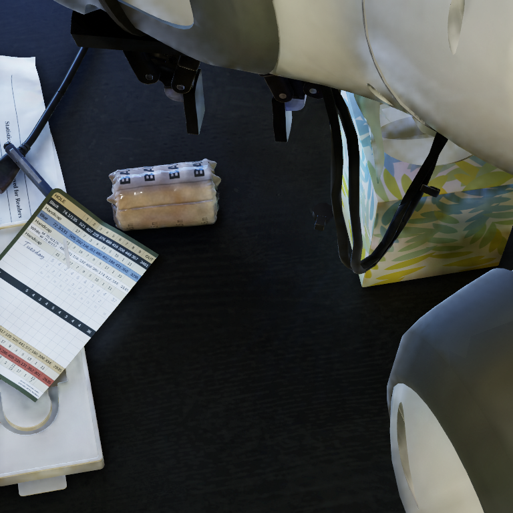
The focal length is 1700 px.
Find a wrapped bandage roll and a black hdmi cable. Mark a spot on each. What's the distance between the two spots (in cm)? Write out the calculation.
Wrapped bandage roll: pixel (154, 200), depth ~ 129.2 cm
Black hdmi cable: pixel (52, 107), depth ~ 137.2 cm
Offset across the image ~ 11.7 cm
Depth offset = 137.2 - 129.2 = 8.0 cm
Straight-line distance = sqrt(offset across the image**2 + depth offset**2) = sqrt(11.7**2 + 8.0**2) = 14.2 cm
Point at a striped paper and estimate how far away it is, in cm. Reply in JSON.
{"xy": [93, 288], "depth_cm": 128.4}
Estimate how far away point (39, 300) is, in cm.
128.0
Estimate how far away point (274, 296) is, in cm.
130.8
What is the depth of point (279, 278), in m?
1.316
